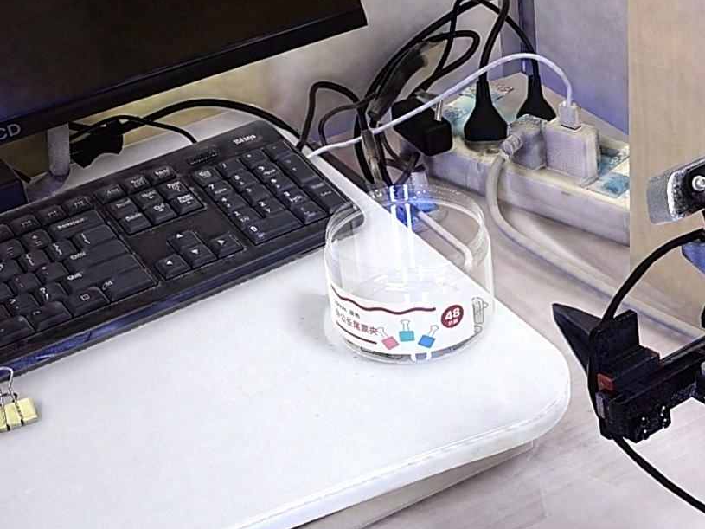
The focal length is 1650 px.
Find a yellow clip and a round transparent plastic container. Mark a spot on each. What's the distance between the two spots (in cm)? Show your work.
Yellow clip: pixel (16, 416), depth ≈ 96.9 cm
Round transparent plastic container: pixel (435, 238), depth ≈ 106.6 cm
Difference in the image plane ≈ 26.5 cm
Depth difference = 106.6 − 96.9 = 9.7 cm
Distance = √(difference in the image plane² + depth difference²) = √(26.5² + 9.7²) = 28.2 cm
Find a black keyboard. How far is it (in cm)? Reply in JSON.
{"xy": [178, 225], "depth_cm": 111.1}
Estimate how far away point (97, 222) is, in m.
1.110
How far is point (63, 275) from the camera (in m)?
1.065
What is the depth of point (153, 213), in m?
1.117
